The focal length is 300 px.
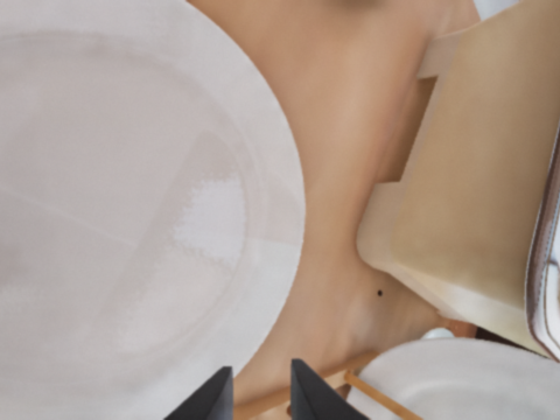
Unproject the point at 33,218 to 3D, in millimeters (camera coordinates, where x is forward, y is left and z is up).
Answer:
(146, 124, -5)

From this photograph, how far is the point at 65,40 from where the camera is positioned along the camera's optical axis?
14.8cm

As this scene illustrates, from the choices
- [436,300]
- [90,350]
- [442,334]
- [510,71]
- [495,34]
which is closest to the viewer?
[90,350]

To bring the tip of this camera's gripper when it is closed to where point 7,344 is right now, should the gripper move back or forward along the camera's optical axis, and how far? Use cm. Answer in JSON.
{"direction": "forward", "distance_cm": 5.9}

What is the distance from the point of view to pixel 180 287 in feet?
0.639

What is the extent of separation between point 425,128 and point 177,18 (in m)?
0.258

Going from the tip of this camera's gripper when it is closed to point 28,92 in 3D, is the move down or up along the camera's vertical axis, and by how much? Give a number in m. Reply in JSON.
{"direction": "up", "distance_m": 0.106}

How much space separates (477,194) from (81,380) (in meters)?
0.294

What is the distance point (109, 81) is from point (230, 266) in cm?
13.8

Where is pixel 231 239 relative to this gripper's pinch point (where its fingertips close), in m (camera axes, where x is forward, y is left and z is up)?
(0.133, 0.030, 0.027)

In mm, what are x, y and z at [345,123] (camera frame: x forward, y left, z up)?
(295, -63, 84)

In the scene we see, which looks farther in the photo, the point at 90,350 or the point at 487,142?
the point at 487,142

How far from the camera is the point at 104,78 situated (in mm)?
161

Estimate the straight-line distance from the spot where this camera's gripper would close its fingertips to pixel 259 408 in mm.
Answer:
186

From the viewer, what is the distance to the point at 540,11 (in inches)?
11.01

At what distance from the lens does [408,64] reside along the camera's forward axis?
355 millimetres

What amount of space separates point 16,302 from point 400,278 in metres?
0.325

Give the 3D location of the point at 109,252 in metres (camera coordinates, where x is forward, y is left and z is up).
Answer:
(0.168, 0.098, -0.024)

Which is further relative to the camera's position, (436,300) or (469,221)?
(436,300)

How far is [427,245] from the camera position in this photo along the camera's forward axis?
25.4 centimetres

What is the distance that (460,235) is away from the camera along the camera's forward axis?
0.771ft

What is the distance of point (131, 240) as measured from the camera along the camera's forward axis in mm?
175

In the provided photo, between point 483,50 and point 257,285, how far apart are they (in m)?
0.321

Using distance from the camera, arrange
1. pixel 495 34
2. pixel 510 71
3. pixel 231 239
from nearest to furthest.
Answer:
pixel 231 239
pixel 510 71
pixel 495 34

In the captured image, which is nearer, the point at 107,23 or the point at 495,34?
the point at 107,23

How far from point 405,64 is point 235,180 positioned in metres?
0.265

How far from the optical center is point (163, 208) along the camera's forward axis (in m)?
0.185
